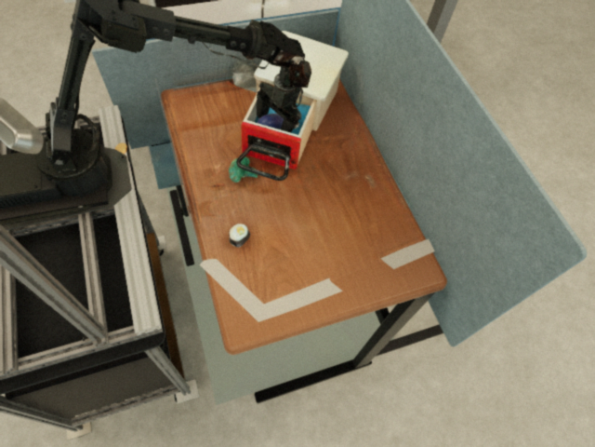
Operator: Is the drawer at (287, 154) more than 100cm from where the picture was taken?
Robot: no
Operator: Depth estimate for the point at (429, 173), please. I need it in centimeters.
Robot: The camera is 75.2cm from the point at (429, 173).
Operator: What's the as-the-crow-flies distance from the point at (525, 100) to the drawer at (287, 154) in centimeters?
Robot: Around 162.3cm.
Operator: what is distance between the point at (553, 352) and the point at (309, 412)
I need it in centimeters.
Robot: I get 81.0cm.
Operator: Along the optical axis, what's the offset from the point at (129, 393) to the point at (525, 100) in centimeters?
Robot: It's 95.0cm farther away.
Operator: Depth ordering question: the point at (553, 352) in front of the point at (475, 154) relative to the camera?
Robot: no
Operator: What's the camera's distance to the point at (309, 412) in centimeters?
Robot: I'd say 126.1cm.
